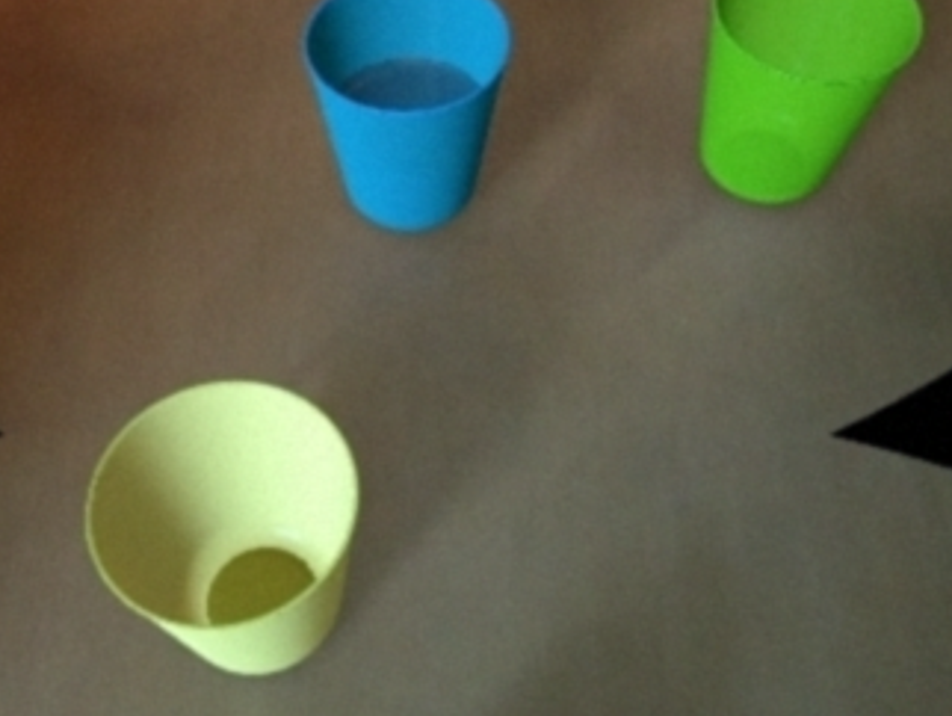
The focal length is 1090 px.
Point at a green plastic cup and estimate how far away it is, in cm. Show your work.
Location: (782, 4)
Edge pixels: (713, 14), (865, 120)
Size in the image = √((865 - 713)² + (120 - 14)²) = 185 px
True size ≈ 7.3 cm
Depth = focal length · true size / size in the image = 1090 · 7.3 / 185 = 43.0 cm
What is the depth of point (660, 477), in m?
0.402
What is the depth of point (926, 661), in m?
0.365
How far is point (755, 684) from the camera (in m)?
0.361
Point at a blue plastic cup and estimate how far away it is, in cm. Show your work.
Location: (450, 51)
Edge pixels: (314, 75), (490, 119)
Size in the image = √((490 - 314)² + (119 - 75)²) = 181 px
True size ≈ 7.4 cm
Depth = focal length · true size / size in the image = 1090 · 7.4 / 181 = 44.6 cm
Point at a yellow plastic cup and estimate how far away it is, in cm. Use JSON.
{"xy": [273, 525], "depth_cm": 39.0}
